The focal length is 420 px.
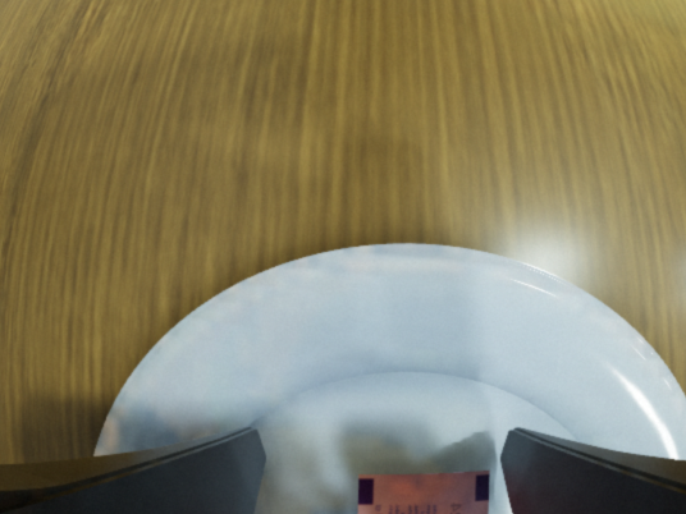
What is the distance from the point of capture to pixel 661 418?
82 mm

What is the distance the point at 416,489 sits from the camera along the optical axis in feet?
0.30

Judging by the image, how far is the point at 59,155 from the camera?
13.3 centimetres

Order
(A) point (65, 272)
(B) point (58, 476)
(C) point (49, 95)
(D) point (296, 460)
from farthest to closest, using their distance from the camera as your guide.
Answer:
1. (C) point (49, 95)
2. (A) point (65, 272)
3. (D) point (296, 460)
4. (B) point (58, 476)

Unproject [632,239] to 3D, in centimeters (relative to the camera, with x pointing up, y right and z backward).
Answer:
(0.7, 8.4, -10.3)

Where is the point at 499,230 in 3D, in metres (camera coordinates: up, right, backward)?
(0.007, 0.042, -0.108)

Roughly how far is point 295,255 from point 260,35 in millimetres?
81

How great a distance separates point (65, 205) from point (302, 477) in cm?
11.9

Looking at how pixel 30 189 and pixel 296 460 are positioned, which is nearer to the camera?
pixel 296 460

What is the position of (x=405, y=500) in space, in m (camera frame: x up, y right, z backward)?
(-0.059, 0.014, -0.091)

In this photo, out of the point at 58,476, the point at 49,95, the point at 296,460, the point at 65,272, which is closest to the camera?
the point at 58,476

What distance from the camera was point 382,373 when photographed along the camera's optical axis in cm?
10.2

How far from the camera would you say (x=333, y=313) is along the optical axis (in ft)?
0.32

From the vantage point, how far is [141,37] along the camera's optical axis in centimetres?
14.1

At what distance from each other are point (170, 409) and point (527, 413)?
9.2 centimetres

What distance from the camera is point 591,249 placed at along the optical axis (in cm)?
10.4

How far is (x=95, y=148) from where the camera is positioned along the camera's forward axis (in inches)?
5.14

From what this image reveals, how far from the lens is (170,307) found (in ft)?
0.37

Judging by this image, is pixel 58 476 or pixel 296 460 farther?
pixel 296 460

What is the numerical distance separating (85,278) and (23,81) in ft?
0.38

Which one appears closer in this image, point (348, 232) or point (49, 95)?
point (348, 232)

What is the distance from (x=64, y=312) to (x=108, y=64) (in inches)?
3.78

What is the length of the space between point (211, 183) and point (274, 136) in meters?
0.02
